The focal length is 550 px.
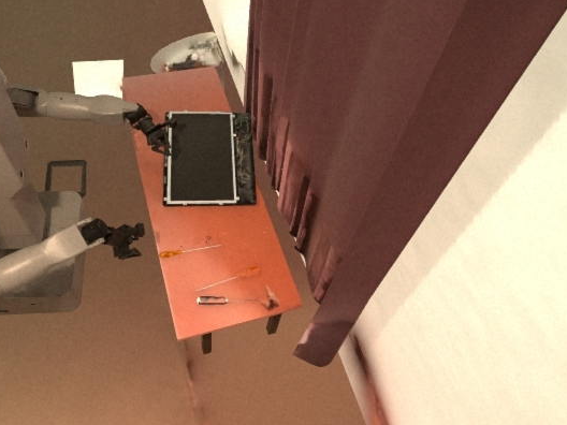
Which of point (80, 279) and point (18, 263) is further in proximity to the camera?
point (80, 279)

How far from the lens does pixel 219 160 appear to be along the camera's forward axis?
2.299 meters

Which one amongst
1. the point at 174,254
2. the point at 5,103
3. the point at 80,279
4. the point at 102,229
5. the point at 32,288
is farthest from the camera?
the point at 80,279

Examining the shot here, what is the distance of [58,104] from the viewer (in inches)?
82.71

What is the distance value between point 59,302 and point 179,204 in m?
0.663

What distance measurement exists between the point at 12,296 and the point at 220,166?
97.3 centimetres

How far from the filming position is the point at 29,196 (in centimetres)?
209.5

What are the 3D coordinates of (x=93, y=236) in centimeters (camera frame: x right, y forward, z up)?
(-61.7, 181.0, -7.8)

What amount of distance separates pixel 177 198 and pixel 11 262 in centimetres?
66.8

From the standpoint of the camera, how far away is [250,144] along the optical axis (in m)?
2.371

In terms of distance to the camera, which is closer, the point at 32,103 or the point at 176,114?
the point at 32,103

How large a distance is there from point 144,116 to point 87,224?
0.568 m

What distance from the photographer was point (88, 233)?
181.4 cm

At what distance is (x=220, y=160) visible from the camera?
230.0cm

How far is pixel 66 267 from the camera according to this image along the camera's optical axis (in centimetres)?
231.0

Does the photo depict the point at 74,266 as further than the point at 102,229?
Yes

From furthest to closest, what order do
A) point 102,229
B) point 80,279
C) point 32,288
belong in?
point 80,279, point 32,288, point 102,229

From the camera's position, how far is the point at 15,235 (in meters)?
2.107

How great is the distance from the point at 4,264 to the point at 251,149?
1.058 metres

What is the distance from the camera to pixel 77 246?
5.840 ft

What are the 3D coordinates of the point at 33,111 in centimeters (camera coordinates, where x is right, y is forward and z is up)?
(-94.1, 210.1, 38.2)

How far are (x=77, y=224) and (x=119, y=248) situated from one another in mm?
181

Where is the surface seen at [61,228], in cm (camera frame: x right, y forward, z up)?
(-95.5, 239.8, -6.7)
